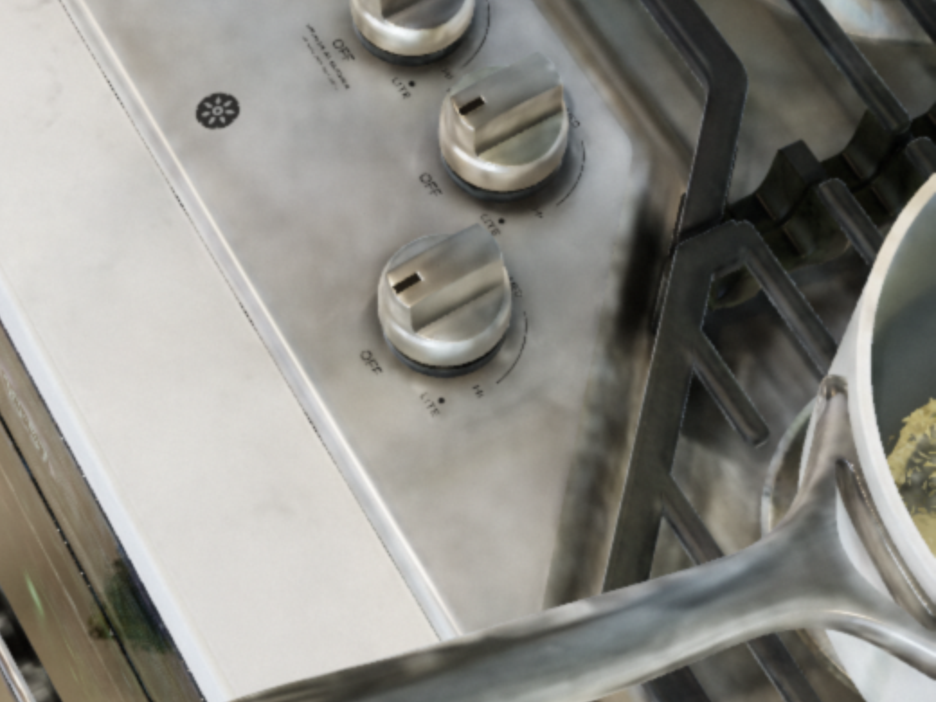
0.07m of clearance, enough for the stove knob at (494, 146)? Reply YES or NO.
YES.
